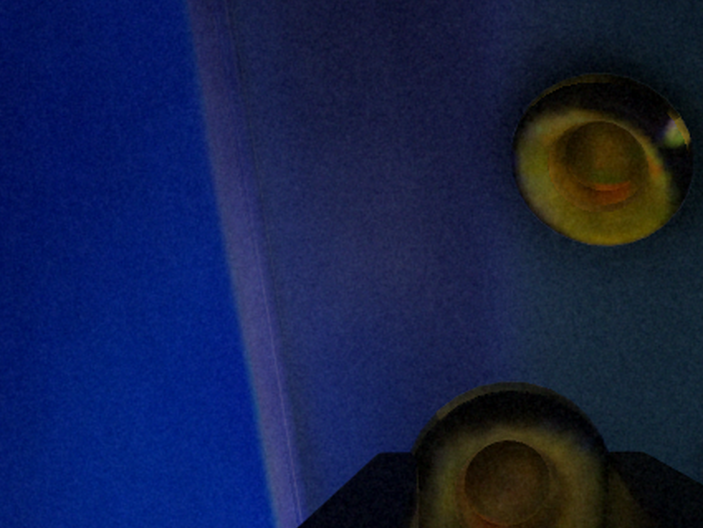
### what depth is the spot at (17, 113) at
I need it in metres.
roughly 0.112 metres

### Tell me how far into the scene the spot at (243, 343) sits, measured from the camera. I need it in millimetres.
roughly 166 millimetres

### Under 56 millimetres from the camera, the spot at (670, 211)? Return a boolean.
false

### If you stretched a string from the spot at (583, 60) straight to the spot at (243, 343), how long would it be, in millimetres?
roughly 71 millimetres

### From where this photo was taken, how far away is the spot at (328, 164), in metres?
roughly 0.149 metres

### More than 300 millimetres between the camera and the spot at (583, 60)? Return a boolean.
false

